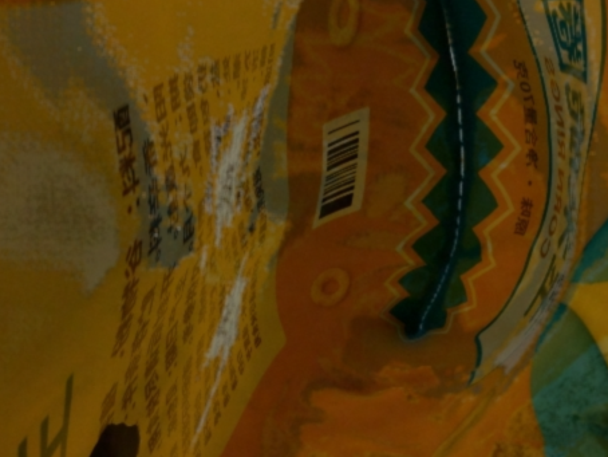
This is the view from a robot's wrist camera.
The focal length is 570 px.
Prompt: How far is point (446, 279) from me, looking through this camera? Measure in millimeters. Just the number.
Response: 216

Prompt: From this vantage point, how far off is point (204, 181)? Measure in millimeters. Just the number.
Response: 79

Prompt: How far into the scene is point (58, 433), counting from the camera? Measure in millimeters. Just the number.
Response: 50

